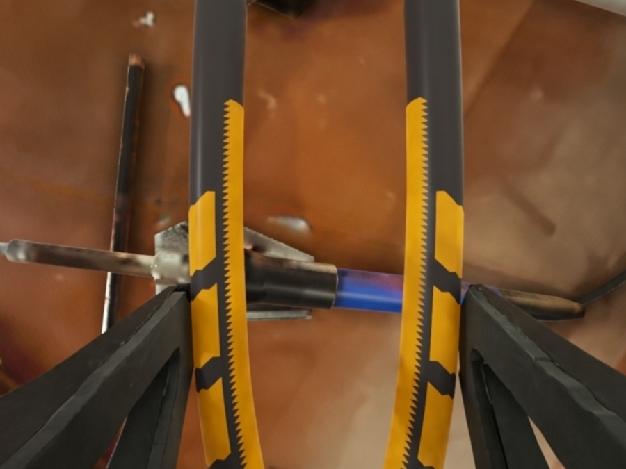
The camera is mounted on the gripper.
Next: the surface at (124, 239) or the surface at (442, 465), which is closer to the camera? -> The surface at (442, 465)
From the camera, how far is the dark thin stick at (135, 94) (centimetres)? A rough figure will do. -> 19 centimetres
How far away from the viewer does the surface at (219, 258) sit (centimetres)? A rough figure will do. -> 9 centimetres
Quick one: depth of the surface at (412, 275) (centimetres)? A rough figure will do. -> 9 centimetres
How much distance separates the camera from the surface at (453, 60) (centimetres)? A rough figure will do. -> 9 centimetres
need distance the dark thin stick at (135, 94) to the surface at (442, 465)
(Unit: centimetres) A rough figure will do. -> 19 centimetres
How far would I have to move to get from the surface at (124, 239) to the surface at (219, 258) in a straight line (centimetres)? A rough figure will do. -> 12 centimetres
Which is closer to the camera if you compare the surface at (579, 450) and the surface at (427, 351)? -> The surface at (579, 450)
